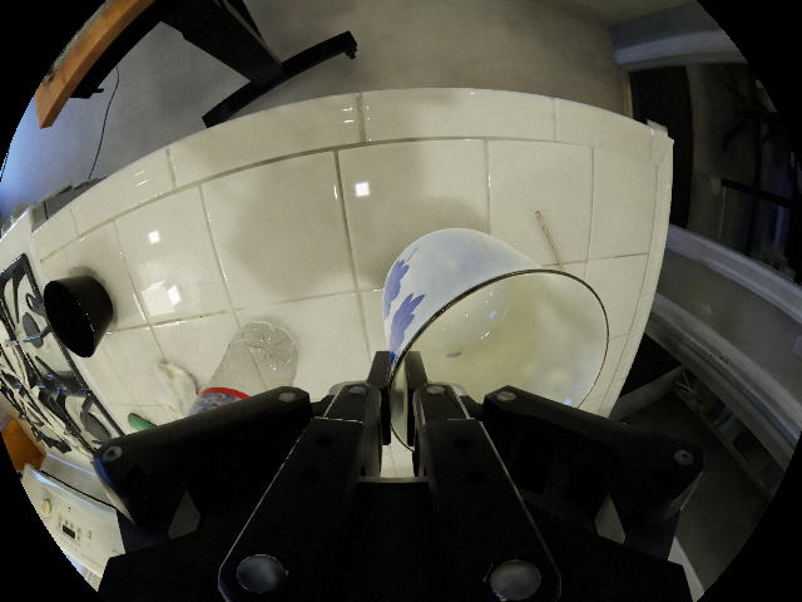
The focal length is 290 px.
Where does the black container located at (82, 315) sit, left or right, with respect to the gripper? left
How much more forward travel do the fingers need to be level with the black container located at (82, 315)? 7 centimetres
